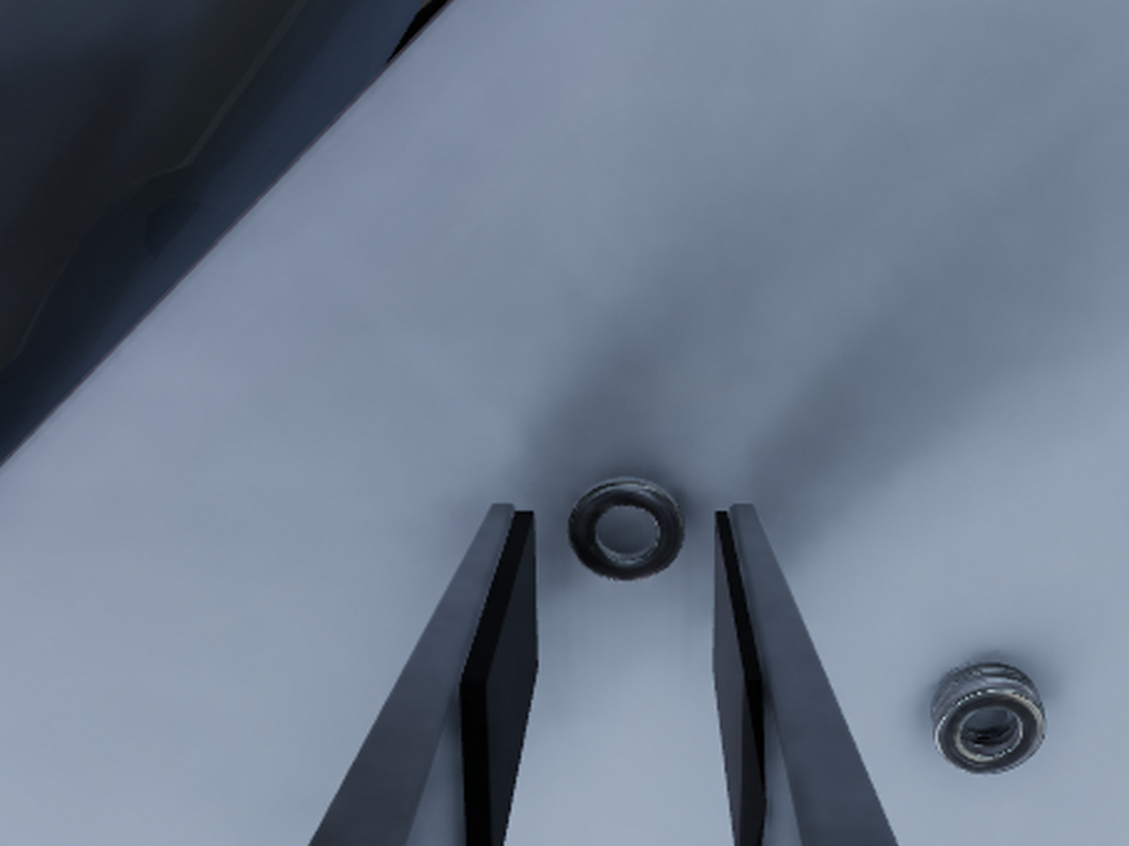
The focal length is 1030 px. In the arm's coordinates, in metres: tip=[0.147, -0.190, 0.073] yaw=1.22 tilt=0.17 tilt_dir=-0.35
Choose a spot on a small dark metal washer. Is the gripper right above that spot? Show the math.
Small dark metal washer: at (601, 566)
Spot straight below the gripper: (623, 564)
Error right in the image ≈ -0.004 m
Error up in the image ≈ 0.000 m
Image right, in the arm's axes = (cos(yaw), sin(yaw)) = (cos(1.22), sin(1.22)) = (0.344, 0.939)
Image up, in the arm's axes = (-sin(yaw), cos(yaw)) = (-0.939, 0.344)
Move = error right × image right + error up × image up = -0.004 × (0.344, 0.939) + 0.000 × (-0.939, 0.344) = (-0.001, -0.004) m
Target = tip + move = (0.147, -0.190) + (-0.001, -0.004) = (0.146, -0.194) m
Distance to move = √((-0.001)² + (-0.004)²) = 0.004 m
Lined up (within 0.02 m)? 0.004 < 0.02, so yes
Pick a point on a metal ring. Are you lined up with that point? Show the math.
Metal ring: at (949, 750)
Spot straight below the gripper: (623, 564)
Error right in the image ≈ 0.058 m
Error up in the image ≈ -0.036 m
Image right, in the arm's axes = (cos(yaw), sin(yaw)) = (cos(1.22), sin(1.22)) = (0.344, 0.939)
Image up, in the arm's axes = (-sin(yaw), cos(yaw)) = (-0.939, 0.344)
Move = error right × image right + error up × image up = 0.058 × (0.344, 0.939) + (-0.036) × (-0.939, 0.344) = (0.054, 0.042) m
Target = tip + move = (0.147, -0.190) + (0.054, 0.042) = (0.201, -0.148) m
Distance to move = √(0.054² + 0.042²) = 0.068 m
Lined up (within 0.02 m)? 0.068 ≥ 0.02, so no
